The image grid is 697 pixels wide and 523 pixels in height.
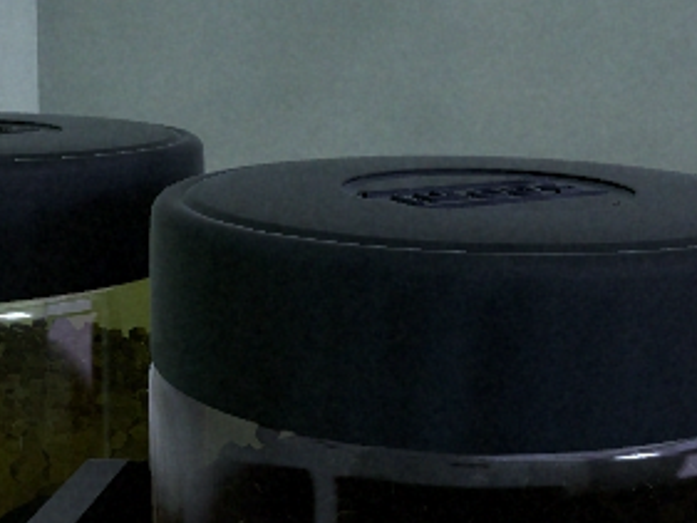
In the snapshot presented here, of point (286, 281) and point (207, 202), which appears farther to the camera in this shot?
point (207, 202)

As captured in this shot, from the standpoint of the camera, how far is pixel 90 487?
138mm

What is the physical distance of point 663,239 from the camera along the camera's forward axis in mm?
119

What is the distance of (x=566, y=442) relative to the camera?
11.5 centimetres

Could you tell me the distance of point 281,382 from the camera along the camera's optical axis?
122 millimetres

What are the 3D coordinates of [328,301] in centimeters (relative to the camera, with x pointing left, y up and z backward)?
(0.2, -0.4, -11.7)

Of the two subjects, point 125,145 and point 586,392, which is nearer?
point 586,392

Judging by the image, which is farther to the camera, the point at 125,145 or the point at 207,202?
the point at 125,145

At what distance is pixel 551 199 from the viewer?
0.149 meters

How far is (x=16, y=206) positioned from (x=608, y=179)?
8.5cm

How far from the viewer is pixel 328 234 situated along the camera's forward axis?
0.122 metres

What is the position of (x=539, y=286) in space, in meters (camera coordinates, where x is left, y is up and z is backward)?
(-0.019, -0.003, -0.112)

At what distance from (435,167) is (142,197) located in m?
0.047

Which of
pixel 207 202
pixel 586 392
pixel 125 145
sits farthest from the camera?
pixel 125 145

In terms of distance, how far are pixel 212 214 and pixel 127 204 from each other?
0.167ft

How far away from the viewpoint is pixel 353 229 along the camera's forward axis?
0.123 meters

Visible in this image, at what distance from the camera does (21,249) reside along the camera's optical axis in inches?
6.78

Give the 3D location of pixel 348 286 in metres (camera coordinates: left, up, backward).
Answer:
(0.000, -0.002, -0.116)

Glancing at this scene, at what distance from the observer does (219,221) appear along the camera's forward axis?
131 mm

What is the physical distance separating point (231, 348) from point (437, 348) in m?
0.025

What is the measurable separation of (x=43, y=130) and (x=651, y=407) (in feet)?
0.460

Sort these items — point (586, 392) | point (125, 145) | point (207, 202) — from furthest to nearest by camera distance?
point (125, 145)
point (207, 202)
point (586, 392)
